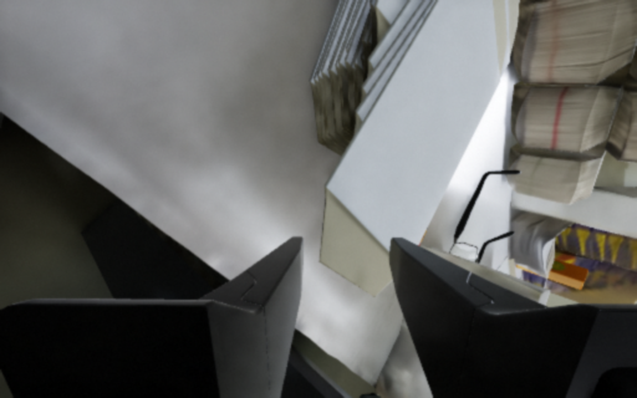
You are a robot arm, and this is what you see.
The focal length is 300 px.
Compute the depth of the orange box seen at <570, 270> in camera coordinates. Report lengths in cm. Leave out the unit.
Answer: 68.8
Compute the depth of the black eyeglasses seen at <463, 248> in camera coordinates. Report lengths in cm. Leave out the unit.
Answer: 35.8
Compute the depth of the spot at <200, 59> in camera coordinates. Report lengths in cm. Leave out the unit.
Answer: 11.3
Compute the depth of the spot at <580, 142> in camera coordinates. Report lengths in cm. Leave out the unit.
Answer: 36.6
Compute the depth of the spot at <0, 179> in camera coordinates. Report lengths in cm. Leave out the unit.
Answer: 73.1
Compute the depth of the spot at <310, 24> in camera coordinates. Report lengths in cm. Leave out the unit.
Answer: 14.4
